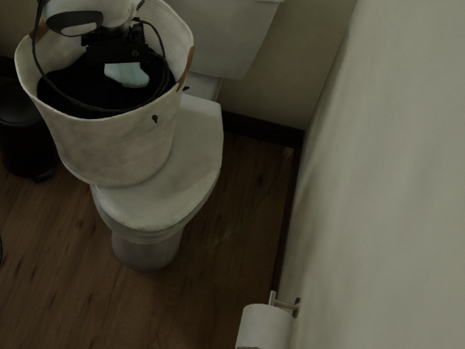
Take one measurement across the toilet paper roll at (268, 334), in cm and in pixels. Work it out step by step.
Real size ≈ 11.6 cm
Opposite edges: (238, 329), (289, 339)
Size in the image = sqrt((289 - 238)^2 + (339 - 329)^2) = 52 px
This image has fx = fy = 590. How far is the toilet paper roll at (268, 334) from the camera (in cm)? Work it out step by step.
Depth = focal length * real size / size in the image = 590 * 11.6 / 52 = 131.6 cm
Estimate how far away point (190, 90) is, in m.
1.853
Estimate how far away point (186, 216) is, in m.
1.585
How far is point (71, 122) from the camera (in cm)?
128.2
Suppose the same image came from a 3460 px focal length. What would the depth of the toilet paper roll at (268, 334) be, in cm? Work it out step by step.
Depth = focal length * real size / size in the image = 3460 * 11.6 / 52 = 771.8 cm
